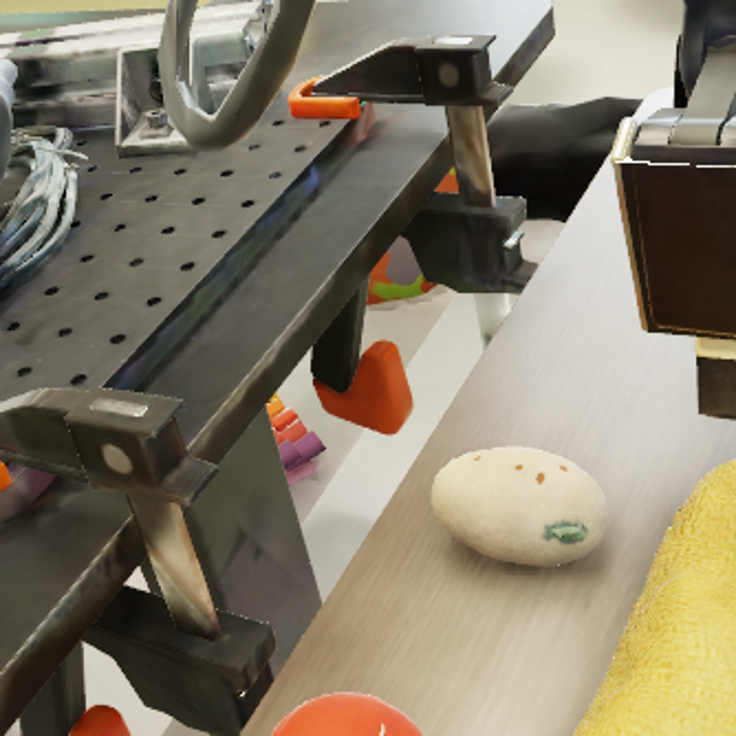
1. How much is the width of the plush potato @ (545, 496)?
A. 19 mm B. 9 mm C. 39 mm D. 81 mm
C
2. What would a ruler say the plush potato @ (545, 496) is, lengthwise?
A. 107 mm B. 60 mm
B
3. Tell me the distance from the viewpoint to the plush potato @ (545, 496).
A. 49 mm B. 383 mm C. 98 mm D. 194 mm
B
